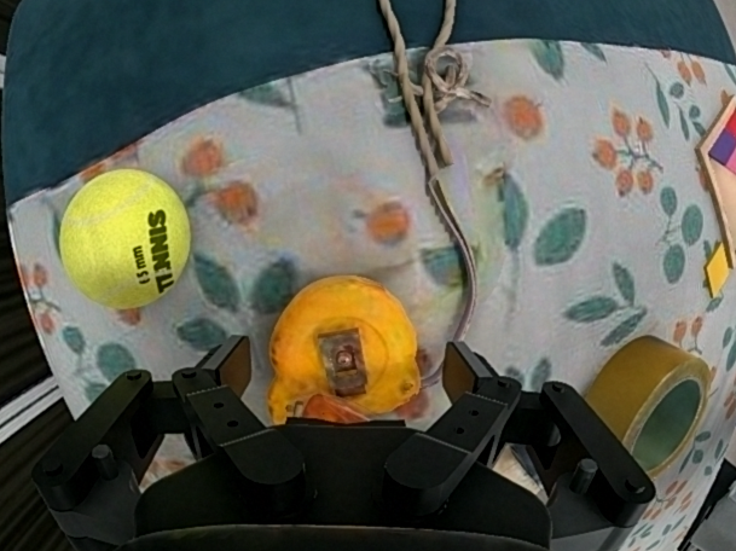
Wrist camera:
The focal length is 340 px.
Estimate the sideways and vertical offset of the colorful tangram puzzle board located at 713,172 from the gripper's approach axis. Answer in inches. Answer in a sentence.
It's 11.5 in to the right and 4.7 in up in the gripper's frame.
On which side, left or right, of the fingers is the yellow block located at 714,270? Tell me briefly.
Should be right.
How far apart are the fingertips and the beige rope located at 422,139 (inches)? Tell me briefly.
4.3 in away.
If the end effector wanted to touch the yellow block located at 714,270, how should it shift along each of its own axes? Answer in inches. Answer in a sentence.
The hand-frame displacement from the fingertips to the yellow block located at 714,270 is 12.1 in to the right, 1.5 in up and 1.2 in forward.
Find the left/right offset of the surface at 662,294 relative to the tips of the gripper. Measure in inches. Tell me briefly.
About 9.2 in to the right, I think.
